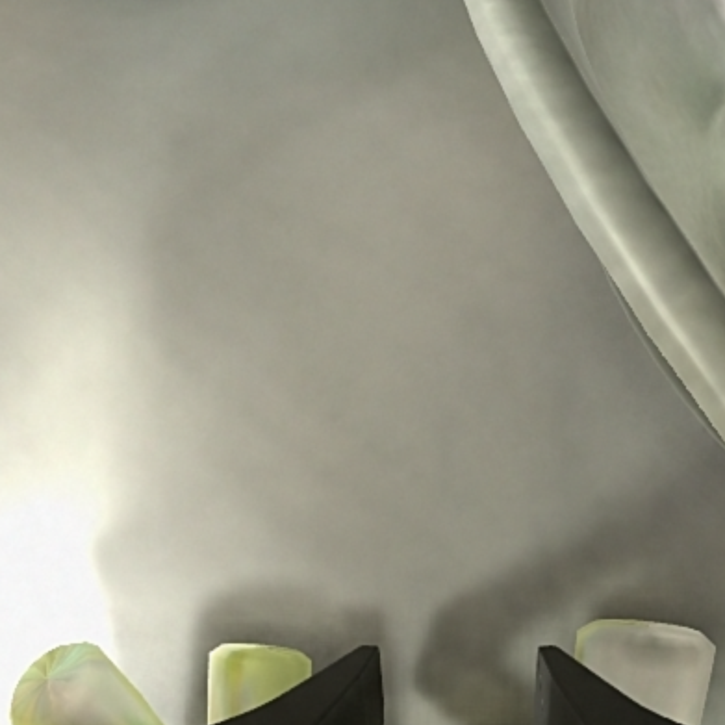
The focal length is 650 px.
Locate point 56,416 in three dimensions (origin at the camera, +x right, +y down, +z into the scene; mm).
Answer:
(-63, 11, 123)

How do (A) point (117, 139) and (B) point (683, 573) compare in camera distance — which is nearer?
(B) point (683, 573)

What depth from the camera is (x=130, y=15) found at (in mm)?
147

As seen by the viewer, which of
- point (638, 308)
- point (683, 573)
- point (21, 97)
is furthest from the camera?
point (21, 97)

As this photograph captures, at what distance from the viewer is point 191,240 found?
0.415 ft

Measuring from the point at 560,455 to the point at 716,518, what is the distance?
3.0cm

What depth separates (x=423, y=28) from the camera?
0.130m

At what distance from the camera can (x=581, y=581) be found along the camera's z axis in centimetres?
10.0

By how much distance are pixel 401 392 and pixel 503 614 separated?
42 millimetres

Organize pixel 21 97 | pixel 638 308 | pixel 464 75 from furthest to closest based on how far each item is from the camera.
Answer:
pixel 21 97, pixel 464 75, pixel 638 308

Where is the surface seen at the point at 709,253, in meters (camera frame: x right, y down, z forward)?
(0.062, -0.020, 0.104)

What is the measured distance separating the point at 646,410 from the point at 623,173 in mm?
80

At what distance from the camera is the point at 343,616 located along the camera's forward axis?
0.345 feet

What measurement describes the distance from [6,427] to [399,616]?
0.090 m

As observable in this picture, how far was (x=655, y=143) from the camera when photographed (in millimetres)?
105

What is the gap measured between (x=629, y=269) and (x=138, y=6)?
16.3cm

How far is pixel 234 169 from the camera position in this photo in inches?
5.06

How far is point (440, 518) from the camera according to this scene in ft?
0.348

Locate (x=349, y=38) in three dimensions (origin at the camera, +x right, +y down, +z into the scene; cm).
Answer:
(-0.5, -7.2, 13.2)

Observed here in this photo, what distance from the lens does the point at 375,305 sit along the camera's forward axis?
117mm

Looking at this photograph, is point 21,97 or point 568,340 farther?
point 21,97

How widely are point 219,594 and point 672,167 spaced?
0.371 feet
